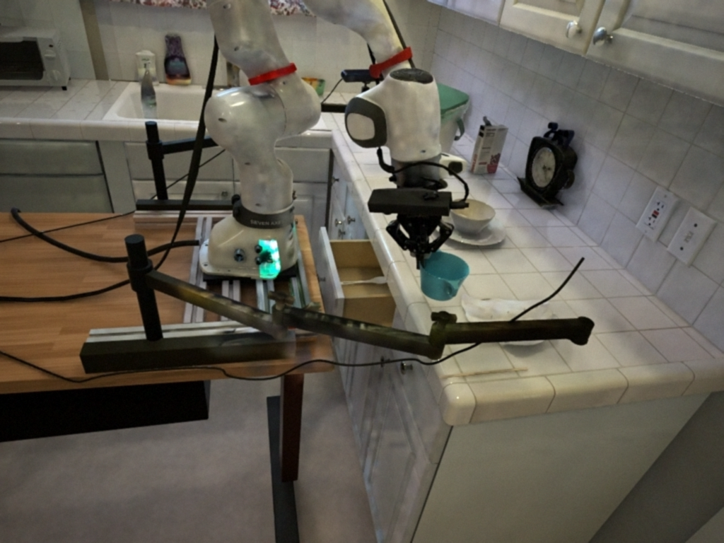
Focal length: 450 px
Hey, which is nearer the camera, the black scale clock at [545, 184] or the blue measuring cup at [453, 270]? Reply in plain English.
From the camera's viewpoint, the closer of the black scale clock at [545, 184] and the blue measuring cup at [453, 270] is the blue measuring cup.

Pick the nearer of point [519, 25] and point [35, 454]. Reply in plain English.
Checking point [519, 25] against point [35, 454], the one with less depth is point [519, 25].

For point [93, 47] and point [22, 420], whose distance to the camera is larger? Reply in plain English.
Of point [93, 47] and point [22, 420], the more remote from the camera is point [93, 47].

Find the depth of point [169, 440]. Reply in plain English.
The distance between the lens and point [169, 440] is 166 centimeters.

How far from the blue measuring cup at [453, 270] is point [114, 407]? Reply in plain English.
The real-world distance between point [114, 407] and the blue measuring cup at [453, 270] is approximately 86 centimeters.

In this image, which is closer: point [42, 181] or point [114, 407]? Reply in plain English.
Comparing how far point [42, 181] and point [114, 407] are from the camera, the nearer is point [114, 407].

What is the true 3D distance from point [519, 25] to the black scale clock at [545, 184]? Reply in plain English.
Taking depth into account, point [519, 25] and the black scale clock at [545, 184] are 50 centimeters apart.

